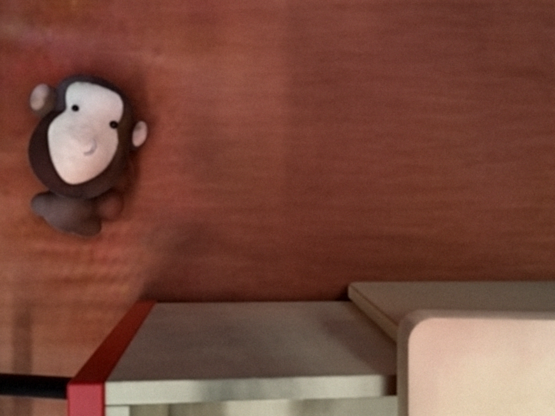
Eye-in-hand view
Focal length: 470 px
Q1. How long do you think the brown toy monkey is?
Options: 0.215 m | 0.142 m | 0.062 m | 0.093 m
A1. 0.062 m

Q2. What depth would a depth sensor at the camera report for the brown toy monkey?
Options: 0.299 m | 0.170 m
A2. 0.170 m

